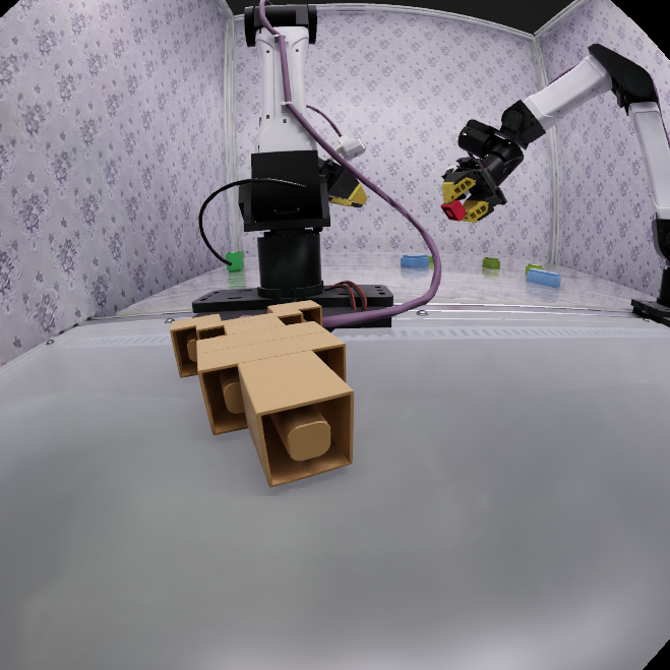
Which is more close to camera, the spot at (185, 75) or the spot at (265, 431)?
spot at (265, 431)
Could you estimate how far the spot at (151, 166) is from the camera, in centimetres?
49.6
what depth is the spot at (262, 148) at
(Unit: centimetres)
26.8
